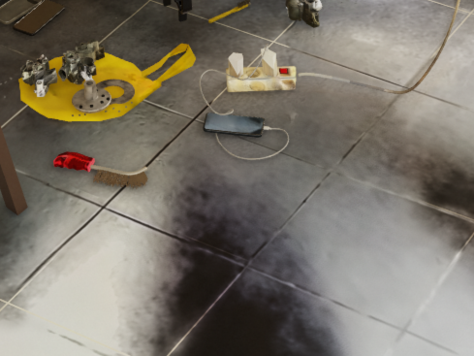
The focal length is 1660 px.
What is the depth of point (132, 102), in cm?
450.5
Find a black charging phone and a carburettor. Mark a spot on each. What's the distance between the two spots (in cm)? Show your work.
Black charging phone: at (231, 125), depth ≈ 441.1 cm
Carburettor: at (306, 12), depth ≈ 476.3 cm
Offset across the image ≈ 41.4 cm
Depth offset = 476.3 - 441.1 = 35.2 cm
Straight-line distance = √(offset across the image² + depth offset²) = √(41.4² + 35.2²) = 54.3 cm
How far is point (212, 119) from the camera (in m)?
4.43
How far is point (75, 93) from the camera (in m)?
4.51
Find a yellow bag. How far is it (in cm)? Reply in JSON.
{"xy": [110, 69], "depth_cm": 462.2}
